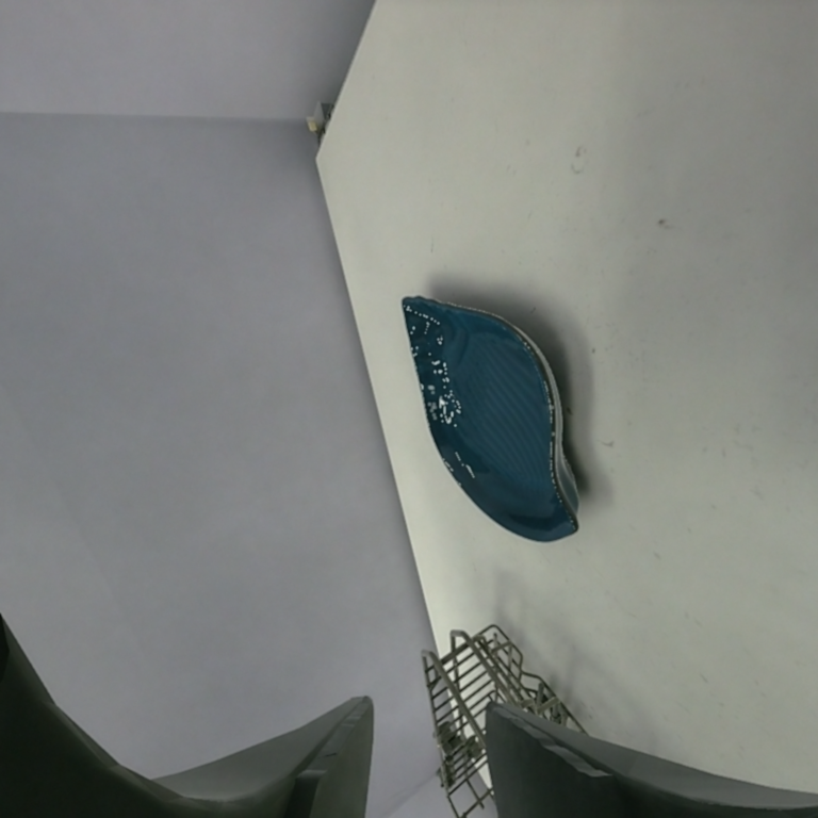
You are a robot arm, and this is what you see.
### Can you tell me the distance from the gripper's fingers to the blue leaf shaped dish located at (504, 434)? Measure in centimeters. Roughly is fine. Answer in JSON.
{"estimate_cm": 20}

### After going 60 centimeters forward, am I still short of pixel (413, 266)? Answer in JSON.
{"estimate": false}

### how far pixel (396, 88) from gripper fingers
Measure in centimeters. Roughly is fine. Answer in JSON.
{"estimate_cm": 37}

### Before approaching pixel (413, 266), how far must I move horizontally and vertically to be lined up? Measure in centimeters. Roughly is fine. Answer in JSON. Positive means right and down.
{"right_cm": 0, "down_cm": -17}

### I'm teleoperating. How do I nudge the gripper in its own frame to get to pixel (713, 240)? Measure in centimeters. Roughly is fine. Answer in JSON. Count right and down and forward as positive.
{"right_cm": 11, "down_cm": -13, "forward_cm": 6}

